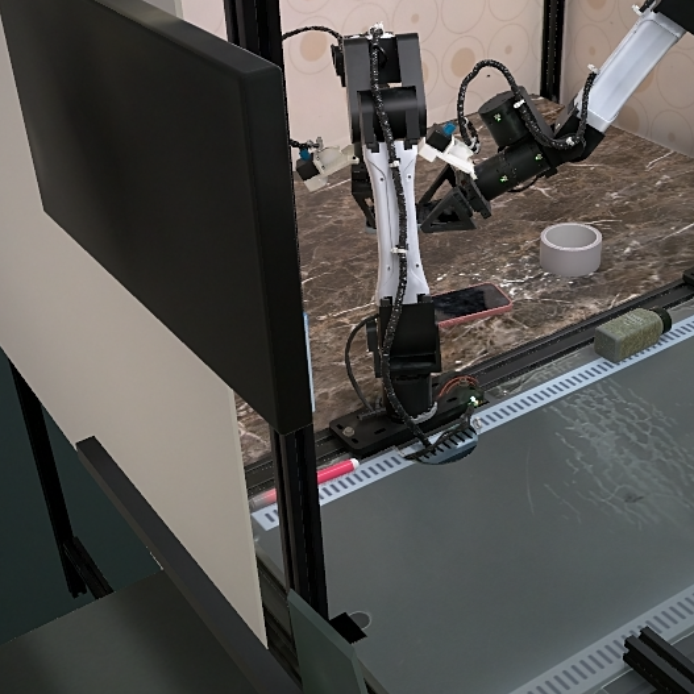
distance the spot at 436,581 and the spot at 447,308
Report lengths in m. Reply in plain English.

The 3D distance between the spot at 436,581 and the spot at 447,308 comes to 0.54 m.

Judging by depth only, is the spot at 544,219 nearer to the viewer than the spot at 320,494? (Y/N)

N

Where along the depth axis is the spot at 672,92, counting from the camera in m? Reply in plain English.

The spot at 672,92 appears at a camera distance of 2.17 m.

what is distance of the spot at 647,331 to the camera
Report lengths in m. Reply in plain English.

Along the camera's viewing axis, the spot at 647,331 is 1.54 m out.

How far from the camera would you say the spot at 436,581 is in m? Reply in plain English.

From the viewpoint of this photo, the spot at 436,581 is 1.22 m away.

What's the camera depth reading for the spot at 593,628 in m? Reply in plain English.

As far as I can tell, the spot at 593,628 is 1.16 m from the camera.

